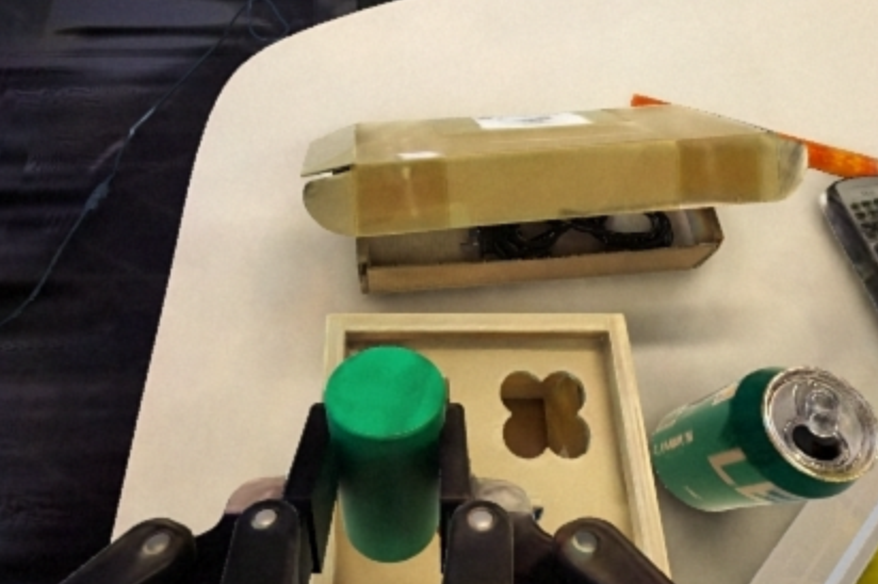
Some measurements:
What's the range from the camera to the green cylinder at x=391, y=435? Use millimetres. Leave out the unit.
122
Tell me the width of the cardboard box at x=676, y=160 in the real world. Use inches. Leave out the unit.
4.8
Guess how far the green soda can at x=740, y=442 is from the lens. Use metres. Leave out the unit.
0.267
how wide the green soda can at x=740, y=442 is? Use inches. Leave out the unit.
2.6
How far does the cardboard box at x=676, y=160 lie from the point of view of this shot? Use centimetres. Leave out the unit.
32.3
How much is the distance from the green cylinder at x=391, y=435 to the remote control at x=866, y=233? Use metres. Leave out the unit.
0.460
